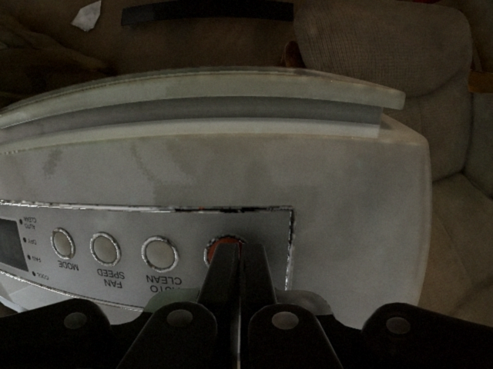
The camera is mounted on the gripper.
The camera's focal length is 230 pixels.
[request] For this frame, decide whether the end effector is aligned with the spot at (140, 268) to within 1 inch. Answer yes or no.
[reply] no
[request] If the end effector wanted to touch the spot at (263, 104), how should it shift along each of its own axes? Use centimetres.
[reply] 0.9 centimetres right, 6.1 centimetres up, 2.6 centimetres forward
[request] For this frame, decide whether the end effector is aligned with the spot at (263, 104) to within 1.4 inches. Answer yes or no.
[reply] no
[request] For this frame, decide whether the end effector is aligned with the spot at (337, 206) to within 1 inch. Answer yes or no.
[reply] no
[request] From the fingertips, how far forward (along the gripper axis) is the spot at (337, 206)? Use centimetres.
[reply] 0.8 centimetres
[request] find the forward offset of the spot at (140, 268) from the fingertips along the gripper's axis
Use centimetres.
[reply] 0.5 centimetres
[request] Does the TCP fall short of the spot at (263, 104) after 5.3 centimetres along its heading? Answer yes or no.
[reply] no
